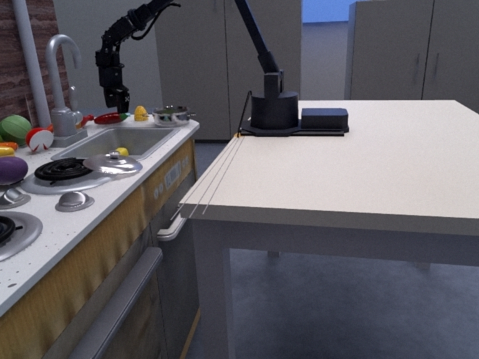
From one end to the other, the silver pot lid at pixel (118, 166) is roughly 9 cm.
In the comparison between the silver pot lid at pixel (118, 166) and the silver pan at pixel (174, 118), the closer to the camera is the silver pot lid.
From the viewpoint of this photo, the red chili pepper at pixel (109, 120) is 101 cm away.
